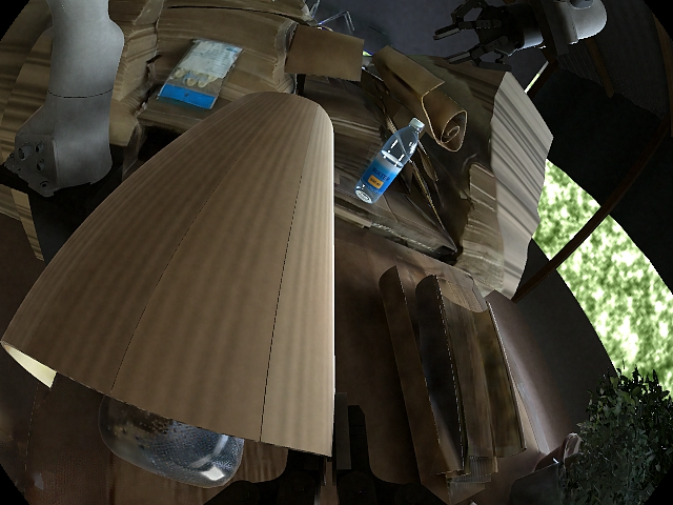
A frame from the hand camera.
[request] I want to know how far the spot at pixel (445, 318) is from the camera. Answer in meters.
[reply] It's 0.436 meters away.
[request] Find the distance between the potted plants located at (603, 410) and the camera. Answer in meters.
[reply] Approximately 0.343 meters.
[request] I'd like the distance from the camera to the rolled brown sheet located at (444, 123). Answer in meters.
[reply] Roughly 0.569 meters.
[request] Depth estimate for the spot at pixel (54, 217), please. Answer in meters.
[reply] Approximately 0.276 meters.
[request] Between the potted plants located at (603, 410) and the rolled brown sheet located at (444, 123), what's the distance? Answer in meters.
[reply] It comes to 0.808 meters.
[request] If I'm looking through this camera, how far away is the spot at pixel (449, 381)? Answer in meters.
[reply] Close to 0.329 meters.
